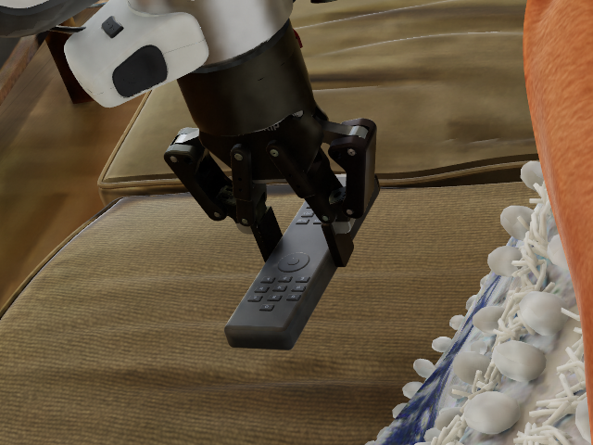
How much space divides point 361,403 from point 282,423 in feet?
0.179

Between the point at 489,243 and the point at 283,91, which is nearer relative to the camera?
the point at 283,91

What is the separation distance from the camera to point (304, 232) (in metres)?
0.784

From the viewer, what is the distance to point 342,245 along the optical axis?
756 millimetres

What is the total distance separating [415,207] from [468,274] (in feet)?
0.387

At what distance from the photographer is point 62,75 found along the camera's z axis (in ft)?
7.481

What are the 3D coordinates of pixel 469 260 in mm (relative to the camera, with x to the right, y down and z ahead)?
(130, 29, 880)

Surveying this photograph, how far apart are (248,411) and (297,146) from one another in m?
0.196

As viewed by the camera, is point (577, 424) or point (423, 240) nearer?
point (577, 424)

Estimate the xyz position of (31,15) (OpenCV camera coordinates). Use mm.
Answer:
(-131, -103, 580)

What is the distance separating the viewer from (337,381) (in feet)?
2.619

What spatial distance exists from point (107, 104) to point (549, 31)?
35.4 cm

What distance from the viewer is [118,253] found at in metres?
0.961

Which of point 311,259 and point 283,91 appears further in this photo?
point 311,259

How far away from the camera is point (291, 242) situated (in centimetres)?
77.7

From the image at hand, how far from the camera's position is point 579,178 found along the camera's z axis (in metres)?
0.278

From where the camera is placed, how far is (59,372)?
0.845m
